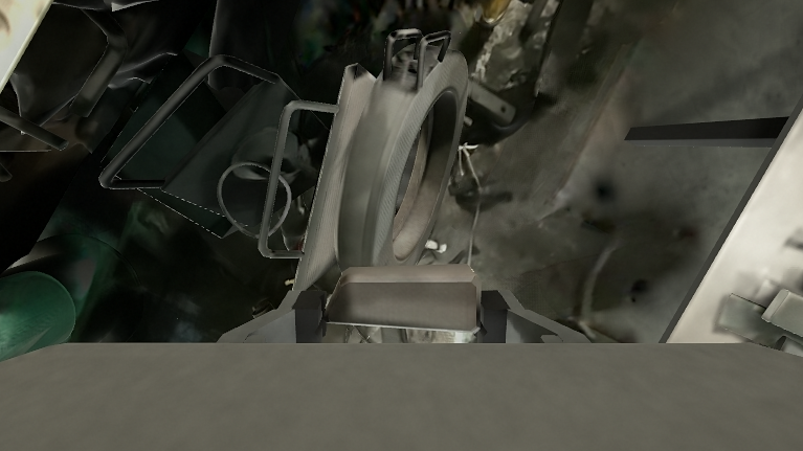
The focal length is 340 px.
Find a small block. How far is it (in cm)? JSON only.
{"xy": [363, 298], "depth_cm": 12.5}
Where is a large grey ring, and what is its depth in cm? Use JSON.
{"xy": [427, 106], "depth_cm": 54.6}
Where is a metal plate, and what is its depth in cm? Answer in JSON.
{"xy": [320, 240], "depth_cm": 47.8}
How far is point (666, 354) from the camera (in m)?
0.080
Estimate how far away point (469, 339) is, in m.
1.013
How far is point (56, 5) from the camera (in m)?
0.489
